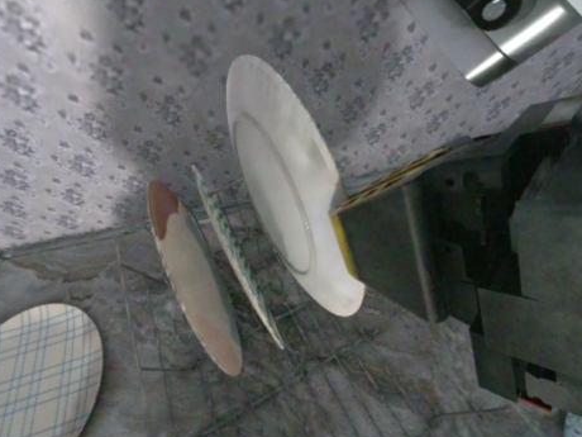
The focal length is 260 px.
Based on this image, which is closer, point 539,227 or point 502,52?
point 539,227

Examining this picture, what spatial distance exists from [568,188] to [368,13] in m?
0.38

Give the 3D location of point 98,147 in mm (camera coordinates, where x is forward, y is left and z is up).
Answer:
(366, 309, 112)

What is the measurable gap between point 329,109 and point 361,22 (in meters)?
0.12

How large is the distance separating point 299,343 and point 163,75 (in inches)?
16.66

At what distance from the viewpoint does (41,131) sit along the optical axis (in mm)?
318

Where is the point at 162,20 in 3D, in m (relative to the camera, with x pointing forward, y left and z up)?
(0.272, 0.150, 0.226)

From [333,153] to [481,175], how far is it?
1.516 feet

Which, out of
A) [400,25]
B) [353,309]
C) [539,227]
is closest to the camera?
[539,227]

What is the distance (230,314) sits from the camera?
407 millimetres

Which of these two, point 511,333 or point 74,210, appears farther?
point 74,210

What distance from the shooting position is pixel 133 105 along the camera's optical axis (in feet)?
1.10

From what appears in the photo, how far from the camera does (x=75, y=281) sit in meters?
0.44

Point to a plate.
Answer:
(268, 134)

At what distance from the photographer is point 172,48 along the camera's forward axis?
0.977 feet

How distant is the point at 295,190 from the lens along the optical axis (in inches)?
7.24

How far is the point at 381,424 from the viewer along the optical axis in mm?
364

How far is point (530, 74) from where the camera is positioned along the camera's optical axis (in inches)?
20.16
